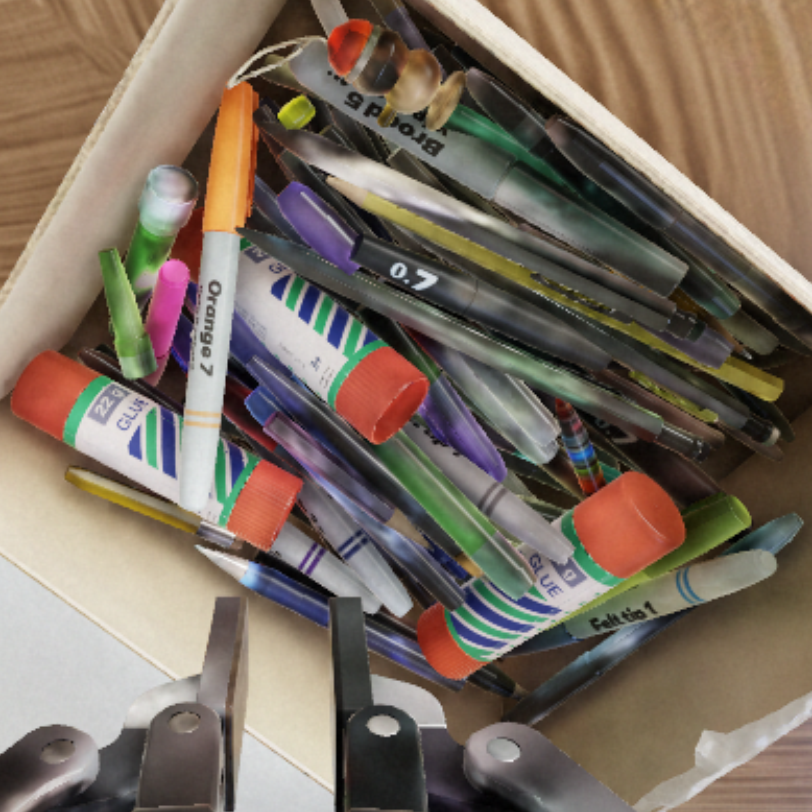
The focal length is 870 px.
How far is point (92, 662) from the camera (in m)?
0.744
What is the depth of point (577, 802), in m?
0.123
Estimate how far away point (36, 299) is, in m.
0.256
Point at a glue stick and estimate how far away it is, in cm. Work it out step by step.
Pixel: (76, 401)
Edges: (90, 457), (127, 388)
Span in pixels = sqrt((127 - 90)^2 + (457 - 388)^2) = 78 px
Physical span: about 2.6 cm
Distance from the camera = focal length * physical span / span in pixels = 870 * 2.6 / 78 = 29.0 cm
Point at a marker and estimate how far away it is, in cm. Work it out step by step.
Pixel: (209, 422)
Edges: (191, 511), (222, 232)
Span in pixels = sqrt((222 - 191)^2 + (511 - 232)^2) = 281 px
Physical span: about 8.6 cm
Distance from the camera = focal length * physical span / span in pixels = 870 * 8.6 / 281 = 26.6 cm
